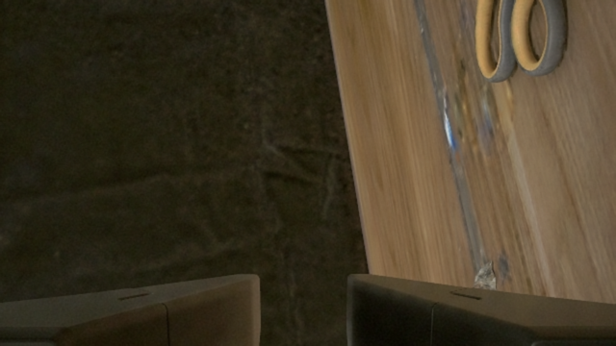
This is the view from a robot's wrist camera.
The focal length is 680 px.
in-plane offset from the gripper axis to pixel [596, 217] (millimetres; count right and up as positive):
(+148, -59)
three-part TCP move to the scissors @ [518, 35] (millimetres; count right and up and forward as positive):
(+122, +29, +293)
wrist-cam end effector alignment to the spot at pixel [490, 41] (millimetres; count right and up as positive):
(+119, +22)
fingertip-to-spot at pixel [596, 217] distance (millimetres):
274
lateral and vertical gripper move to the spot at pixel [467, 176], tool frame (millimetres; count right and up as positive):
(+115, -75)
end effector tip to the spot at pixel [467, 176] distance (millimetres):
390
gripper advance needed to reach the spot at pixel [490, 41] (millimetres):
343
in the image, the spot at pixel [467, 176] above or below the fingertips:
above
